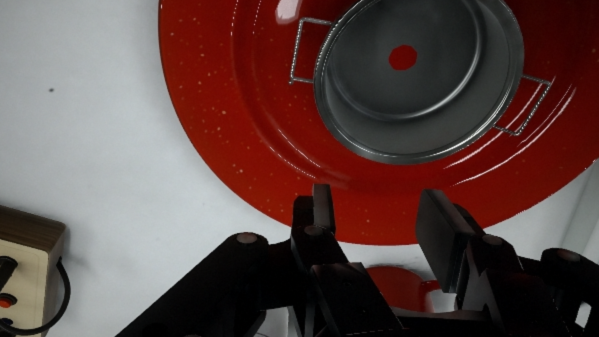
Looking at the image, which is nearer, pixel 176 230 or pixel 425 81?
pixel 425 81

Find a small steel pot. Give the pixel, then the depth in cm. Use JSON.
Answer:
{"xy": [427, 95], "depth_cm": 25.3}

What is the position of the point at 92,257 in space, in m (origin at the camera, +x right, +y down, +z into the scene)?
(-0.170, 0.073, 0.354)

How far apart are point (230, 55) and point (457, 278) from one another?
16.1 cm

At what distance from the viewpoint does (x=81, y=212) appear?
323mm

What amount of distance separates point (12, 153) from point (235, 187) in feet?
0.510

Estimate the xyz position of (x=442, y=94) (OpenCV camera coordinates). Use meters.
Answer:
(0.083, -0.043, 0.252)

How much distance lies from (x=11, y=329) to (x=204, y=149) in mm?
189

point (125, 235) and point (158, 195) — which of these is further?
point (125, 235)

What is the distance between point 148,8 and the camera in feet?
0.756

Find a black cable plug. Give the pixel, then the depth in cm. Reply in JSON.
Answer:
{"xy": [2, 272], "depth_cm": 30.5}

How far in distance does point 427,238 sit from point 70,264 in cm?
31.8

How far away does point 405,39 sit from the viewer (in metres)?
0.233

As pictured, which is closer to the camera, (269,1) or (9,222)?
(269,1)

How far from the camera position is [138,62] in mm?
249

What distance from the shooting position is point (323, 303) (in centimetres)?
8.9

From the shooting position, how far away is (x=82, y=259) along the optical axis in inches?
14.01

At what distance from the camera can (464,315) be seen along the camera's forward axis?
9.6 cm

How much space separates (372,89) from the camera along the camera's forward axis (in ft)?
0.825
